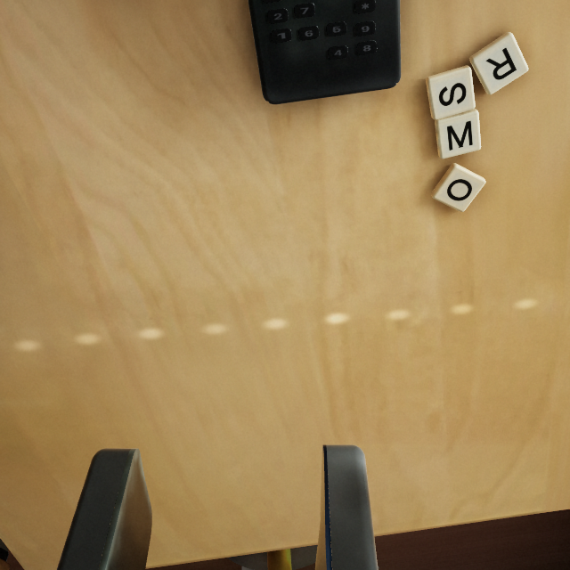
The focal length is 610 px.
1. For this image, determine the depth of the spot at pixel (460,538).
approximately 1737 mm
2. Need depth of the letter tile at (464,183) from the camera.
approximately 283 mm
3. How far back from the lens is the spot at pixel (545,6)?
approximately 246 mm
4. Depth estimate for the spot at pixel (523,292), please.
approximately 326 mm
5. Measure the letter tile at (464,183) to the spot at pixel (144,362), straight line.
approximately 195 mm
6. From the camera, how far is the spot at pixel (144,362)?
approximately 344 mm
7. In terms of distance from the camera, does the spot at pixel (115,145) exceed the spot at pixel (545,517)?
no
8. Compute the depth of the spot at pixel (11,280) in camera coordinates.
approximately 310 mm
